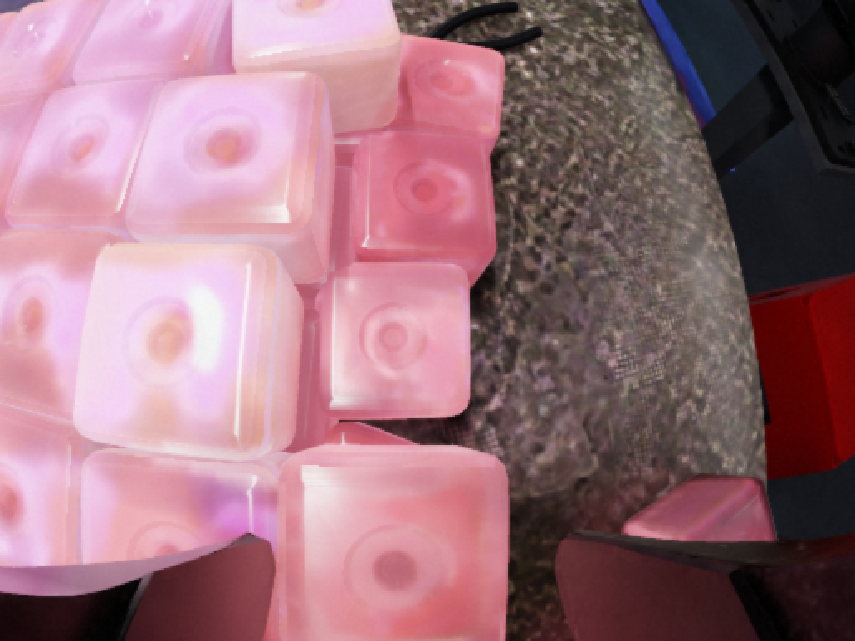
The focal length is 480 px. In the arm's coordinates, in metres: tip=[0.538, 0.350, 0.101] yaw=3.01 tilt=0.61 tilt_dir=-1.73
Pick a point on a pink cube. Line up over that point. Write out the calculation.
Pink cube: pixel (377, 308)
Going straight down, the gripper lands at: (410, 524)
Error right in the picture ≈ -0.008 m
Error up in the picture ≈ 0.065 m
Picture right, in the arm's axes = (cos(yaw), sin(yaw)) = (cos(3.01), sin(3.01)) = (-0.991, 0.131)
Picture up, in the arm's axes = (-sin(yaw), cos(yaw)) = (-0.131, -0.991)
Move = error right * picture right + error up * picture up = -0.008 * (-0.991, 0.131) + 0.065 * (-0.131, -0.991) = (-0.001, -0.065) m
Goal = tip + move = (0.538, 0.350) + (-0.001, -0.065) = (0.537, 0.285) m
Distance to move = sqrt((-0.001)^2 + (-0.065)^2) = 0.065 m
Lined up to begin with (within 0.02 m)? 0.065 >= 0.02, so no
